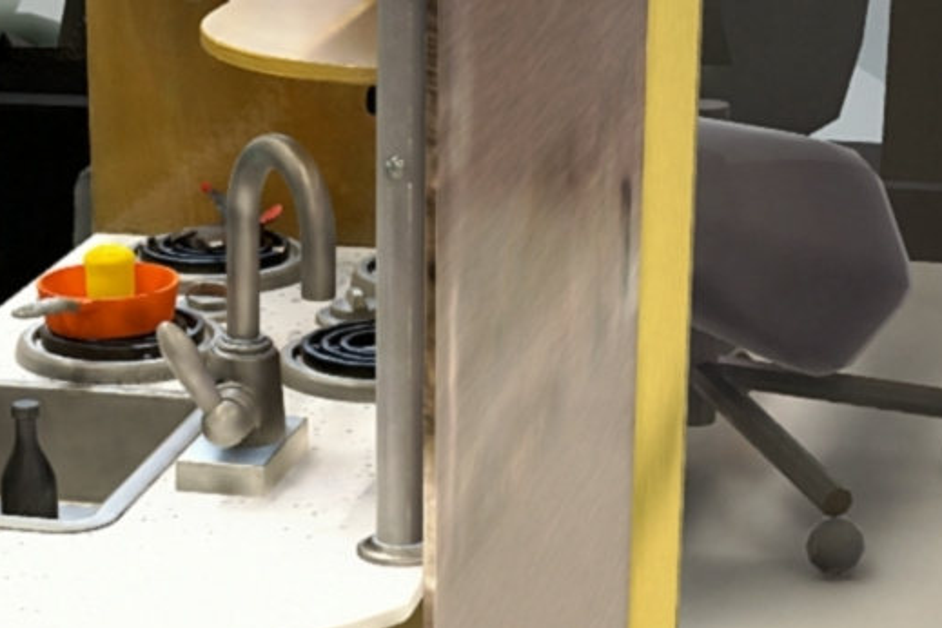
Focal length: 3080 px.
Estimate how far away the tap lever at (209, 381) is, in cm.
163.9
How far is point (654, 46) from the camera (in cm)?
209.8
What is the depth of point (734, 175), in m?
3.058
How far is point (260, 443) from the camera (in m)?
1.680
